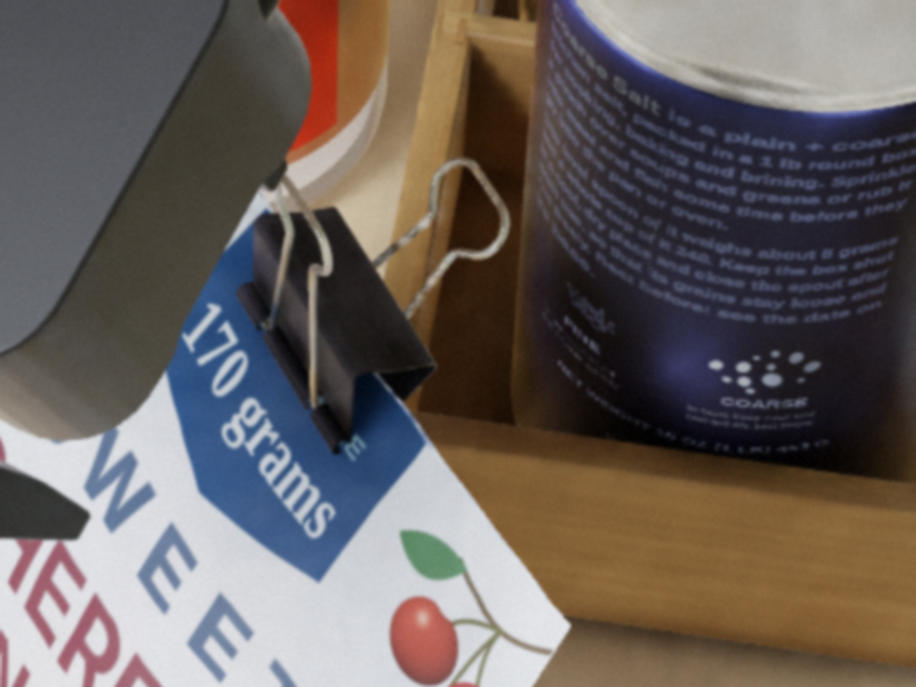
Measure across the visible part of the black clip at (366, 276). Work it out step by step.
Actual size ≈ 4.2 cm
Edges: (265, 345), (495, 191)
Size in the image = √((495 - 265)² + (345 - 191)²) = 277 px
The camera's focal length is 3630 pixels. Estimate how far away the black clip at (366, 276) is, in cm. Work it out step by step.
Distance = focal length · actual size / size in the image = 3630 · 4.2 / 277 = 55.0 cm
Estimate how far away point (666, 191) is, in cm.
60.0
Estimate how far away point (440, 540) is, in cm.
51.1
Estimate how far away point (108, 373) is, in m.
0.336
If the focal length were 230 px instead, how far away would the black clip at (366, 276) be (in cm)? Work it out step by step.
Distance = focal length · actual size / size in the image = 230 · 4.2 / 277 = 3.5 cm
